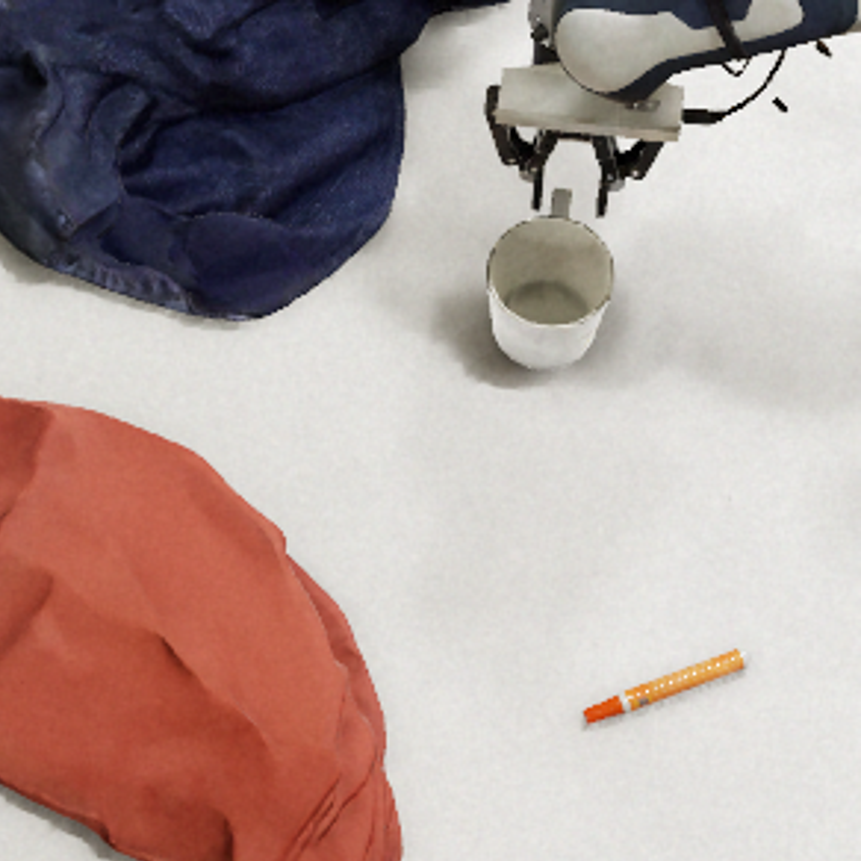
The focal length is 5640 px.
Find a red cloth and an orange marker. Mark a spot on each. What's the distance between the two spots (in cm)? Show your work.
Red cloth: at (234, 661), depth ≈ 410.1 cm
Orange marker: at (629, 697), depth ≈ 414.0 cm
Gap across the image ≈ 29.3 cm
Depth gap = 414.0 − 410.1 = 3.9 cm
Total distance = √(gap across the image² + depth gap²) = √(29.3² + 3.9²) = 29.6 cm
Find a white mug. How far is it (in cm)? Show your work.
Pixel: (529, 305)
Edge pixels: (510, 228), (586, 348)
Apparent size = √((586 − 510)² + (348 − 228)²) = 142 px
Physical size ≈ 10.7 cm
Depth = focal length × physical size ÷ apparent size = 5640 × 10.7 ÷ 142 = 425.0 cm
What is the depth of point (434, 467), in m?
4.234
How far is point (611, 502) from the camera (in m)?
4.218
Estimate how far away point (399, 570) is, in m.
4.203
